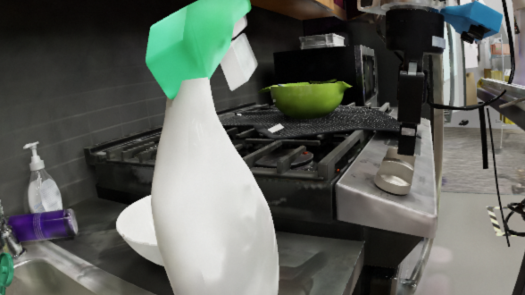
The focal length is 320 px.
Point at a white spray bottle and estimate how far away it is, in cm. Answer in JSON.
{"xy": [212, 258], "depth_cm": 19.9}
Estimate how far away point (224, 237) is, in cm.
20.6
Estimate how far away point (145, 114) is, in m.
0.806
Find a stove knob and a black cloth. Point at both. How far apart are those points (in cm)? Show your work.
Stove knob: at (393, 180), depth ≈ 39.1 cm
Black cloth: at (343, 115), depth ≈ 78.2 cm
Gap across the image ≈ 13.6 cm
Depth gap = 78.2 − 39.1 = 39.1 cm
Straight-line distance = √(gap across the image² + depth gap²) = √(13.6² + 39.1²) = 41.4 cm
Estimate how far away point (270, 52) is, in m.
1.449
